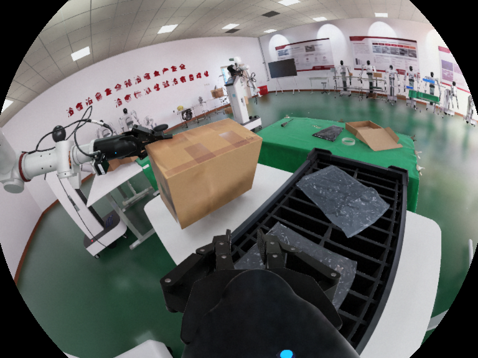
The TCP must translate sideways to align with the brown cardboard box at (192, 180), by 11.4 centimetres to the left.
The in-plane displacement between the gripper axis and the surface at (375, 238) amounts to 29.7 centimetres to the right and 6.4 centimetres down.
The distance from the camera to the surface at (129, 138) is 39.6 centimetres.
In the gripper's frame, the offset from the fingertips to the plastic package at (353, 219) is 22.4 centimetres to the right, 1.4 centimetres down and 7.3 centimetres forward.
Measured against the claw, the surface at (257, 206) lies right.
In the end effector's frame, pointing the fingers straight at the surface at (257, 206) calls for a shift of 7.5 centimetres to the right and 4.6 centimetres down.
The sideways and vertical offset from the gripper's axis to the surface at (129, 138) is 30.5 centimetres to the left and 17.3 centimetres up.
